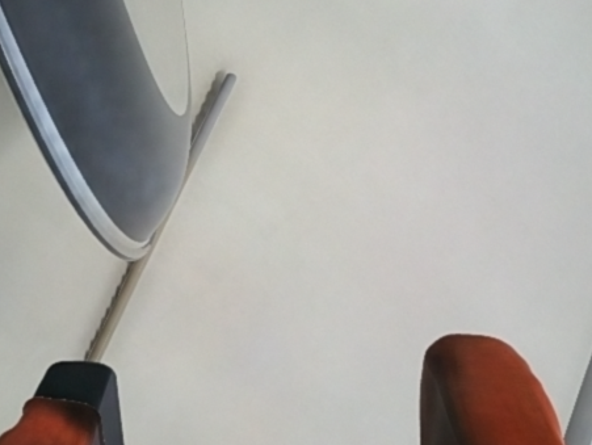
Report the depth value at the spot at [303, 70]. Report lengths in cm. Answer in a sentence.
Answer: The spot at [303, 70] sits about 46.9 cm away.
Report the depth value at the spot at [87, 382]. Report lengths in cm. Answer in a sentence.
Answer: The spot at [87, 382] sits about 11.2 cm away.
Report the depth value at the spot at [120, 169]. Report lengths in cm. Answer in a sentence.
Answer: The spot at [120, 169] sits about 20.5 cm away.
